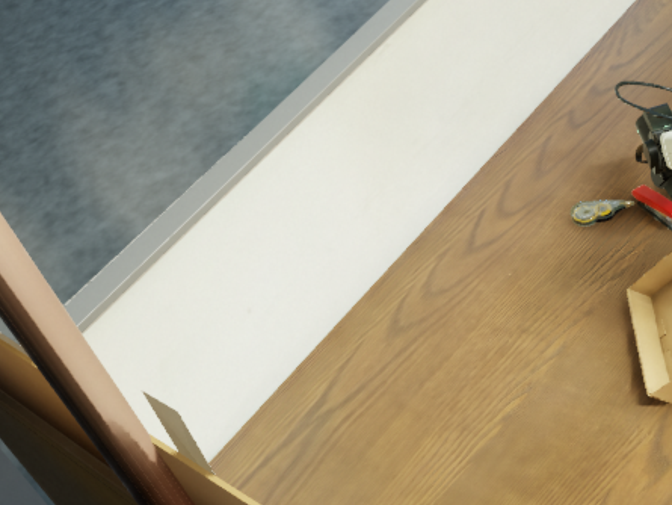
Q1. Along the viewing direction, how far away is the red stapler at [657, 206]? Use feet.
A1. ~6 ft

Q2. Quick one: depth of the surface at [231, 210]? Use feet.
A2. ~5 ft

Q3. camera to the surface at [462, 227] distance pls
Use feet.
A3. ~6 ft

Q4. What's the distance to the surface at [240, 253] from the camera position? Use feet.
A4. ~5 ft

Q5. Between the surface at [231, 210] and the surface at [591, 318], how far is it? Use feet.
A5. ~2 ft

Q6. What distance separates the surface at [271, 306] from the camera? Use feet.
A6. ~5 ft

